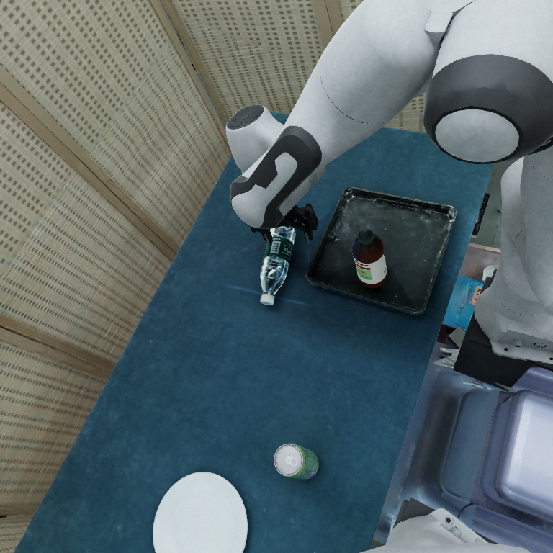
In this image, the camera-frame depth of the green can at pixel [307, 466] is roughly 80 centimeters.
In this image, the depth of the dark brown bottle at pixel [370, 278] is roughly 97 centimeters.
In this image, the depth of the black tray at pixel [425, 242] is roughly 103 centimeters.
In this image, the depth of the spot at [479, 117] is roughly 35 centimeters.
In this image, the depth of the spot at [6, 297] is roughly 116 centimeters.
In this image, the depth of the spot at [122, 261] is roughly 150 centimeters.
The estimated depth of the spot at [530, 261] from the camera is 58 centimeters.
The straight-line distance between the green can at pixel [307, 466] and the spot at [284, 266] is 45 centimeters.
